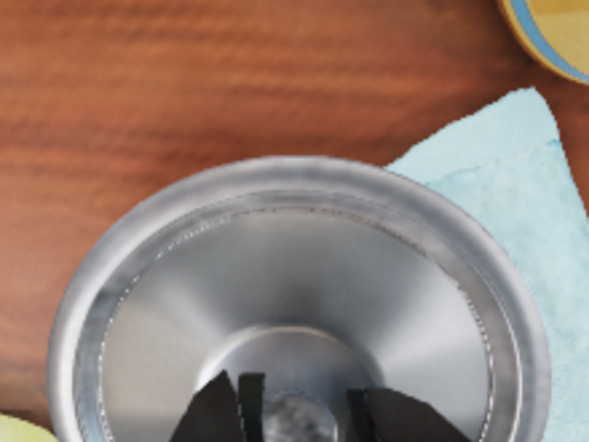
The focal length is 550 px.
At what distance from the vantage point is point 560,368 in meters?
0.15

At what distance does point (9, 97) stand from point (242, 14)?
5.7 cm

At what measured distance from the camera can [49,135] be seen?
0.413ft

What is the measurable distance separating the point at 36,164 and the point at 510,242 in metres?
0.12

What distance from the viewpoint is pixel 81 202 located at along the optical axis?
131 mm

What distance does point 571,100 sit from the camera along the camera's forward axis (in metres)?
0.14

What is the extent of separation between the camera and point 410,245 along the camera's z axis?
10.4cm

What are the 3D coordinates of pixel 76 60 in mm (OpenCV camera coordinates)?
(-51, -37, 122)

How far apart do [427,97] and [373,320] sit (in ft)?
0.19

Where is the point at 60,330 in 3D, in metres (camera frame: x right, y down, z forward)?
(-0.047, 0.022, 0.102)

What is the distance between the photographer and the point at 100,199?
131 millimetres

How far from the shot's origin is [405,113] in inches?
5.29

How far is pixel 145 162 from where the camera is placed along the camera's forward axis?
0.13 metres

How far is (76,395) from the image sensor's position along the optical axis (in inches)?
4.16

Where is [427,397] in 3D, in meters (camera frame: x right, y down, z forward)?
(0.025, 0.035, 0.110)
